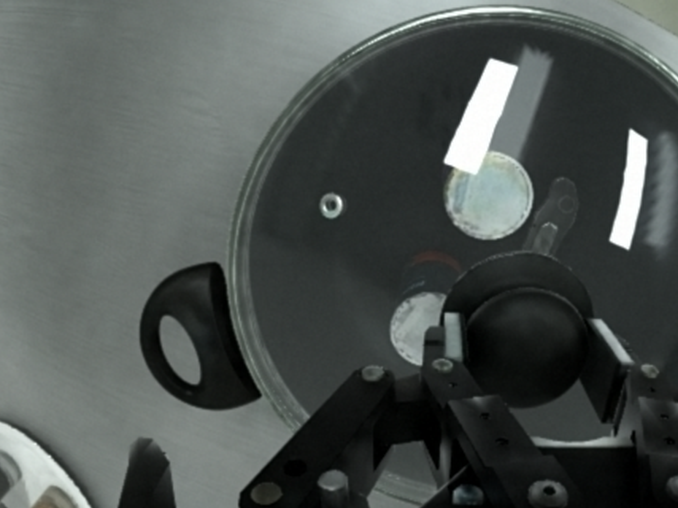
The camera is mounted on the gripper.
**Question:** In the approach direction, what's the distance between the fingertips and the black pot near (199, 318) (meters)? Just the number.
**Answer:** 0.038

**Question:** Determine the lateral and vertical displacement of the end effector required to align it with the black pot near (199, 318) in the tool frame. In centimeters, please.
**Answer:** 14.7 left, 1.3 down

